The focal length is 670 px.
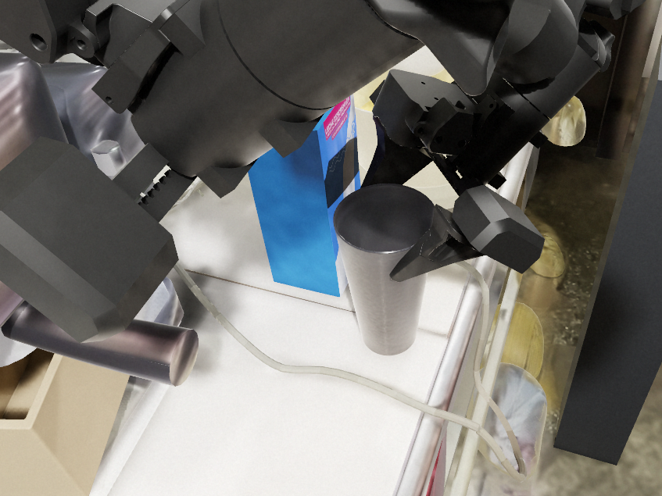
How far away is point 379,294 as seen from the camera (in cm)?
51.6

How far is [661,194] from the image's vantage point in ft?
3.169

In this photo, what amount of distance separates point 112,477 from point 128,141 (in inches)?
10.12

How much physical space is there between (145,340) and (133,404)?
185 mm

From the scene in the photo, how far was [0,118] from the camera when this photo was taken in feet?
1.181

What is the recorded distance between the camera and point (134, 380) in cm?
56.2

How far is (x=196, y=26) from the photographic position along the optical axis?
0.690 feet

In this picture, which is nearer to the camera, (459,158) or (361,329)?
(459,158)

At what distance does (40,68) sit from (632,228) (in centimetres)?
90.9

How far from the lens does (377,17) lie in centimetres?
17.8

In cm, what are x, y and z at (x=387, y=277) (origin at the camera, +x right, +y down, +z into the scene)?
(4.2, 2.2, 49.8)

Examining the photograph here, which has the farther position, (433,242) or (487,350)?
(487,350)

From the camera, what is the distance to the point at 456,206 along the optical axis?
0.430m

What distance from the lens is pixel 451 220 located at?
17.27 inches

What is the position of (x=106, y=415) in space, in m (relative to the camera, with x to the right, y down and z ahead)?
(-0.161, 0.120, 0.492)

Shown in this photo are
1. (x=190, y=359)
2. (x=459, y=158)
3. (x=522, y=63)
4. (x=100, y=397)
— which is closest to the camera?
(x=522, y=63)

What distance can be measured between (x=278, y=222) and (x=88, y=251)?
1.251 feet
